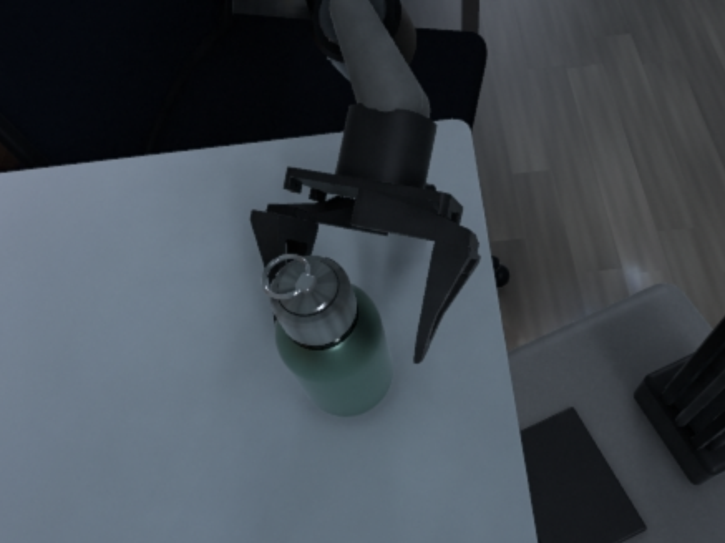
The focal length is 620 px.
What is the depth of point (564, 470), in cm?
93.1
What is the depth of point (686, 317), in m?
1.035
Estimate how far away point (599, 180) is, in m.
1.432
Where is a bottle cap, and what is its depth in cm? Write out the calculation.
Pixel: (297, 298)
Edge pixels: (293, 254), (330, 342)
Span in pixels = √((330 − 293)² + (342 − 254)²) = 95 px
Physical span ≈ 5.2 cm
Depth = focal length × physical span / span in pixels = 620 × 5.2 / 95 = 33.9 cm
